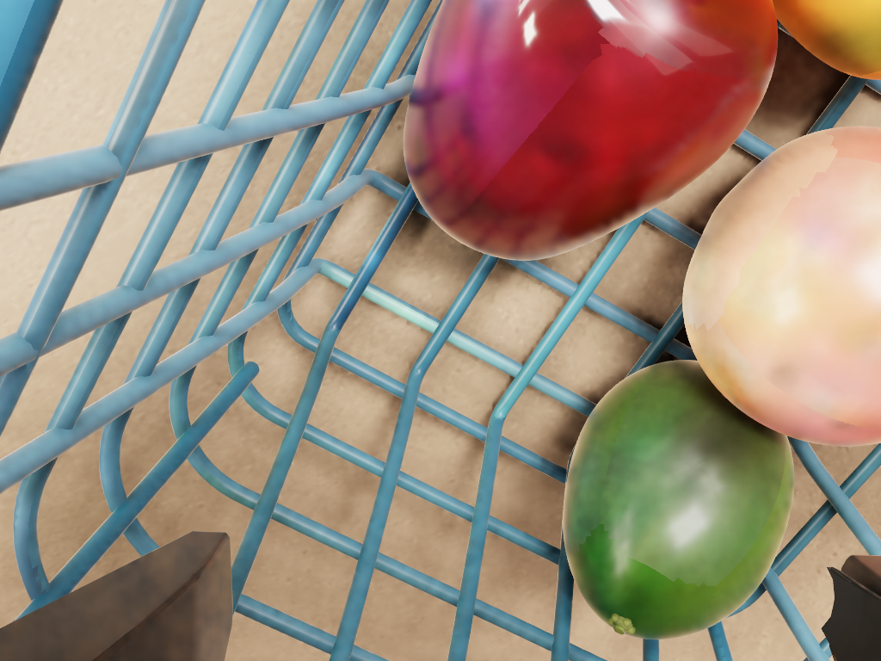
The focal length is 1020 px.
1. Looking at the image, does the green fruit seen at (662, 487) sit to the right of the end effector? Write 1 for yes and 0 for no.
1
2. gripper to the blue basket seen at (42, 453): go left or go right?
Left
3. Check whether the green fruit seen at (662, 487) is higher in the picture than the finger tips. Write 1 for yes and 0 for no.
1
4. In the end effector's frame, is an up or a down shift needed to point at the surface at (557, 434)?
Down
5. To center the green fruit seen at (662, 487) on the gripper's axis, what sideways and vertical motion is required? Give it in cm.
Right by 4.2 cm and down by 4.5 cm
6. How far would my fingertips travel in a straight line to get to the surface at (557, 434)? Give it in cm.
20.8 cm
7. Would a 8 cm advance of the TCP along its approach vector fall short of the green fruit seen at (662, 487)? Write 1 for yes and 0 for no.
1
